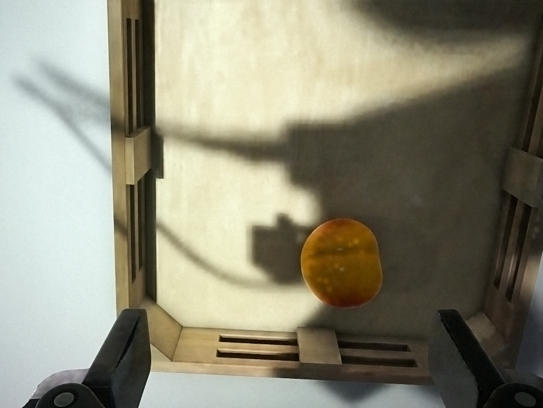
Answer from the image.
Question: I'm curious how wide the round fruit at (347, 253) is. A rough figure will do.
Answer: about 5 centimetres

